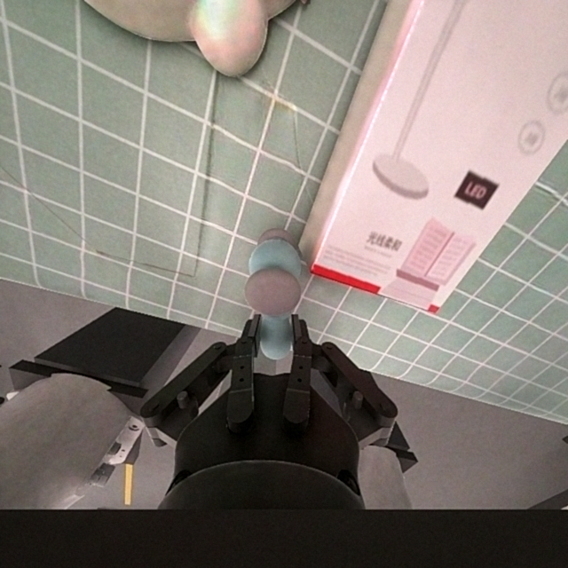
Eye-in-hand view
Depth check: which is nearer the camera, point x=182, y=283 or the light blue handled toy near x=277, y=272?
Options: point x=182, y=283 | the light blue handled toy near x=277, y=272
the light blue handled toy near x=277, y=272
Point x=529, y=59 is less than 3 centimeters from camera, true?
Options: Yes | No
No
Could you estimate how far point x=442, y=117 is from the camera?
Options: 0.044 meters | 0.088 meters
0.088 meters
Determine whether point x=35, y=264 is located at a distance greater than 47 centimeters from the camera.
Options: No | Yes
No
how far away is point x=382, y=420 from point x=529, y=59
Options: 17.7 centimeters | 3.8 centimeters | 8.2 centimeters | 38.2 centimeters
17.7 centimeters
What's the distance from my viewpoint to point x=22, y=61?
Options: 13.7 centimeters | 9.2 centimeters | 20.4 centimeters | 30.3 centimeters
13.7 centimeters
